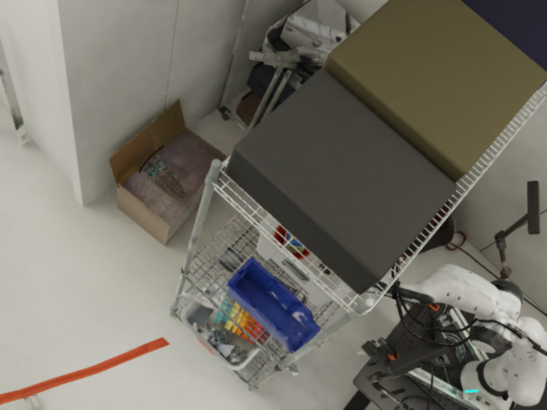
Work out how much farther the blue plastic bin at (258, 283) lies from the camera than the spot at (488, 43) does. I need it in m. -> 0.65 m.
what's the real distance the spot at (167, 353) to the blue plastic bin at (258, 283)
I need it in m. -> 0.79 m.
Camera distance of the spot at (40, 168)? I need it in m. -> 3.20 m.
More than 5 m between the camera and the spot at (224, 230)? Write 1 for yes and 0 for no. -> 0
Find the distance between the spot at (167, 353) and the camera. I need it in m. -> 3.00 m.
Could you estimate how far the spot at (13, 181) is from the camera? I need it in m. -> 3.15 m.
How far does the spot at (414, 247) lie from the point of view of this shot? I need it in m. -> 3.39 m.
